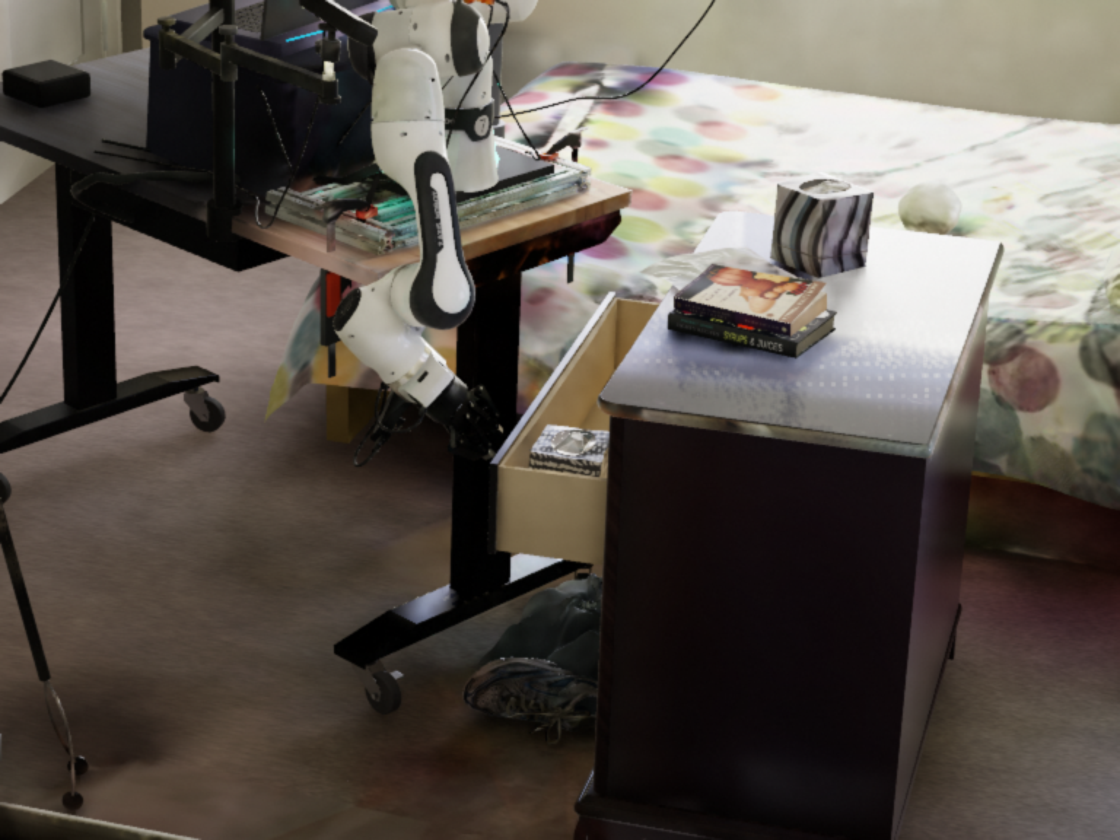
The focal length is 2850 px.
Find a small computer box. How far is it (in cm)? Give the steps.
Position in the image: (50, 85)
Opposite edges: (4, 93), (88, 74)
Size in the image = √((88 - 4)² + (93 - 74)²) = 86 px
True size ≈ 16.1 cm
Depth = focal length · true size / size in the image = 2850 · 16.1 / 86 = 533.5 cm
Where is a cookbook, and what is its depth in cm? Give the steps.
Position in the image: (754, 290)
Opposite edges: (682, 288), (823, 312)
Size in the image = √((823 - 682)² + (312 - 288)²) = 143 px
True size ≈ 22.1 cm
Depth = focal length · true size / size in the image = 2850 · 22.1 / 143 = 440.5 cm
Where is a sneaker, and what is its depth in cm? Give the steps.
Position in the image: (503, 678)
Opposite edges: (523, 719), (549, 660)
Size in the image = √((549 - 523)² + (719 - 660)²) = 64 px
True size ≈ 10.9 cm
Depth = focal length · true size / size in the image = 2850 · 10.9 / 64 = 485.4 cm
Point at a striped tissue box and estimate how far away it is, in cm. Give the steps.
Position in the image: (805, 235)
Opposite edges: (774, 214), (870, 223)
Size in the image = √((870 - 774)² + (223 - 214)²) = 96 px
True size ≈ 15.8 cm
Depth = focal length · true size / size in the image = 2850 · 15.8 / 96 = 469.1 cm
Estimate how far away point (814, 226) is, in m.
4.60
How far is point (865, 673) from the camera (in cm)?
419.8
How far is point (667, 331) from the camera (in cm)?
438.4
